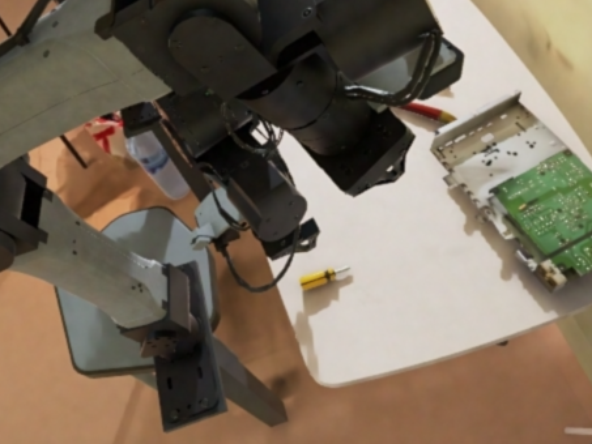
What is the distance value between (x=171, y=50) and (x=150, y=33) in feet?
0.041

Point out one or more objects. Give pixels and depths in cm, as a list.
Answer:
- green circuit board (575,222): 65.3 cm

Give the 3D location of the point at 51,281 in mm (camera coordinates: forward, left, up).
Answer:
(480, 217, -51)

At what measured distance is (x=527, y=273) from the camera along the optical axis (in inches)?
27.14

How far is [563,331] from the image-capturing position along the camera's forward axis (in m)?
1.213

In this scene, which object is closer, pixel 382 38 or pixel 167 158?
pixel 382 38

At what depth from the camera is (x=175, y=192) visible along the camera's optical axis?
155.0 cm

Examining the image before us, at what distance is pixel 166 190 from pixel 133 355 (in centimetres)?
66.8

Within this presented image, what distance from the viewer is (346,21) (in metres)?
0.279

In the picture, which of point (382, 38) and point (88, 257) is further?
point (88, 257)

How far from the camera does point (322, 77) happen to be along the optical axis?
12.59 inches

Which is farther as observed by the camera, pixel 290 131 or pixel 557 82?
pixel 557 82

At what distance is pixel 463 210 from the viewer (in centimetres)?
74.5

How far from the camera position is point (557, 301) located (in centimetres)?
66.8

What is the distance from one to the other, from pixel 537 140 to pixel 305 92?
545 mm

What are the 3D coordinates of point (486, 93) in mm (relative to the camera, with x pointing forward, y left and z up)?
(829, -301, 205)

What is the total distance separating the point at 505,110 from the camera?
774 millimetres

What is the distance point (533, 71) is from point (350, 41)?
744 mm
